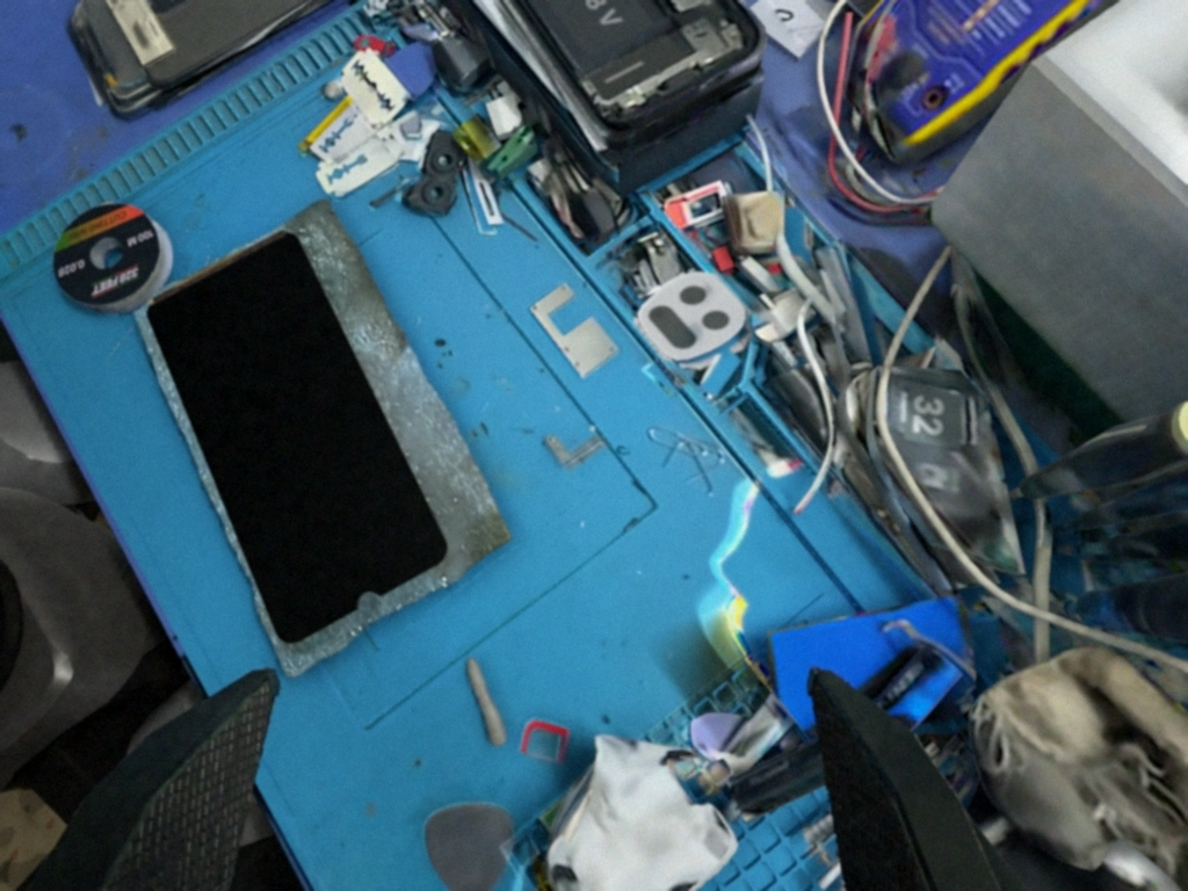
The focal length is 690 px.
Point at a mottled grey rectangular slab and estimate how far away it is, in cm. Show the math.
Location: (458, 507)
Edges: (208, 493), (423, 374)
Apparent size = √((423 − 208)² + (493 − 374)²) = 246 px
Actual size ≈ 9.8 cm
Depth = focal length × actual size / apparent size = 690 × 9.8 / 246 = 27.5 cm
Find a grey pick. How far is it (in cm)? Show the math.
Location: (472, 835)
Edges: (424, 847), (512, 847)
Apparent size = 512 − 424 = 88 px
Actual size ≈ 3.2 cm
Depth = focal length × actual size / apparent size = 690 × 3.2 / 88 = 25.1 cm
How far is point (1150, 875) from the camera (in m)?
0.191
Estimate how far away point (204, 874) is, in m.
0.090
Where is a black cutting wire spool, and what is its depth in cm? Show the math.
Location: (71, 263)
Edges: (71, 299), (151, 219)
Apparent size = √((151 − 71)² + (299 − 219)²) = 113 px
Actual size ≈ 4.9 cm
Depth = focal length × actual size / apparent size = 690 × 4.9 / 113 = 29.9 cm
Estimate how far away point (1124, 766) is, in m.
0.201
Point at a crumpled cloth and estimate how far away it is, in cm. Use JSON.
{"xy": [1108, 759], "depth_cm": 20.4}
